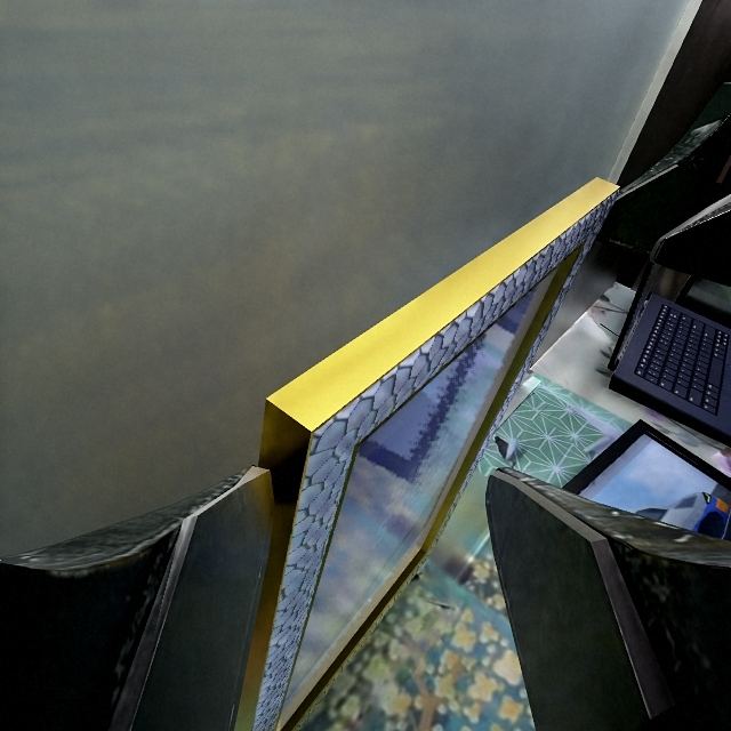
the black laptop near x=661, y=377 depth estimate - 82 cm
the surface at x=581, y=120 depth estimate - 46 cm
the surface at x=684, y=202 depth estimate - 31 cm
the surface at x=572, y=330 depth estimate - 93 cm
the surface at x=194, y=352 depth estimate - 22 cm
